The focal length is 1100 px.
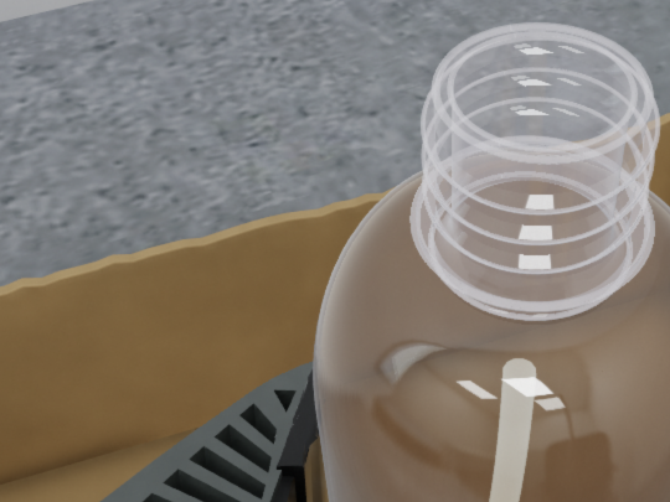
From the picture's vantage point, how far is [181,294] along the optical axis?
0.17 m

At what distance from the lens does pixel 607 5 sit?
0.27 metres

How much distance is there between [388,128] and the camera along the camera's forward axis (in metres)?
0.24

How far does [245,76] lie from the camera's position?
260 millimetres

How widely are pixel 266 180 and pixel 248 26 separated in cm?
5.7

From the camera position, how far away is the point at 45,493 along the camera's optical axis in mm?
183

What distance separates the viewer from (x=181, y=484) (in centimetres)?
9.8

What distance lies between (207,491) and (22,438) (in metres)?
0.09

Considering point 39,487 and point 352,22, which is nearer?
point 39,487

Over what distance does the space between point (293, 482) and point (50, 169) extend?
0.529 feet

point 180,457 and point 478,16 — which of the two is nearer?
point 180,457

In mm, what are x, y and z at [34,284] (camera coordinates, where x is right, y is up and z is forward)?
(-42, -5, 157)

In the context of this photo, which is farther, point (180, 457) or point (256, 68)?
point (256, 68)

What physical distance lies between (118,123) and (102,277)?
3.89 inches

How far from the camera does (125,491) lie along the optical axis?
3.72 inches

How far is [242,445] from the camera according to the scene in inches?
4.03

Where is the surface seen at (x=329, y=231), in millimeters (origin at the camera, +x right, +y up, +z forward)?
(-1, 3, 166)
